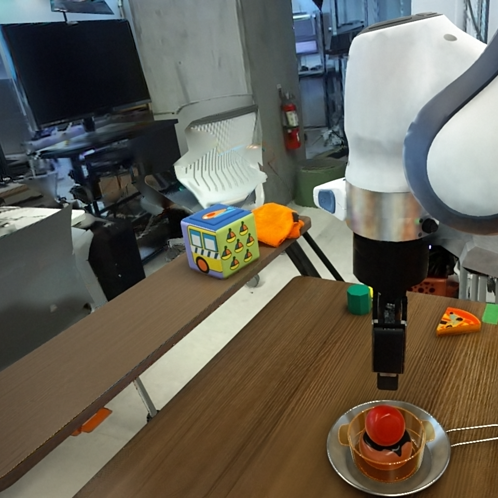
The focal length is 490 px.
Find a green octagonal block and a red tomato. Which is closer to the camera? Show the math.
Green octagonal block: at (362, 297), depth ~ 82.2 cm
Red tomato: at (386, 416), depth ~ 52.4 cm
Comparison: 52.4 < 82.2
Answer: red tomato
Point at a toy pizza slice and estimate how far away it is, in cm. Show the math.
Pixel: (447, 324)
Edge pixels: (439, 323), (476, 317)
Size in the image = sqrt((476 - 439)**2 + (323 - 317)**2) = 37 px
Real size ~ 6.0 cm
Distance from the camera = focal length * real size / size in the image = 490 * 6.0 / 37 = 79.5 cm
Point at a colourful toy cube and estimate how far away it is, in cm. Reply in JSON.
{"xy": [225, 230], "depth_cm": 69.2}
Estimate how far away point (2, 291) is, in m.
1.122
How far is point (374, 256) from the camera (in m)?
0.451
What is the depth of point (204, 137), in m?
2.093
